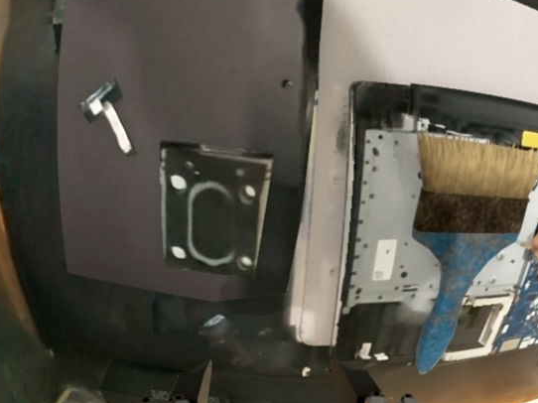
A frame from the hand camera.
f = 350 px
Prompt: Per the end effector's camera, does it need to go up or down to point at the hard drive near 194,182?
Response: up

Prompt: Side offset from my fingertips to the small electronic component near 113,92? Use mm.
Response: left 99 mm

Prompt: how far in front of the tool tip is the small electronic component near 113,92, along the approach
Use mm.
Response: approximately 5 mm

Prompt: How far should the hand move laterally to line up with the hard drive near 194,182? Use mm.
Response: left 49 mm

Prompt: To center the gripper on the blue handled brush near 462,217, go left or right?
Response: right

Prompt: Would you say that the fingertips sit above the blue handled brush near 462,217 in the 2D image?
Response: no

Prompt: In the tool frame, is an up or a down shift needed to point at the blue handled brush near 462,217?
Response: up

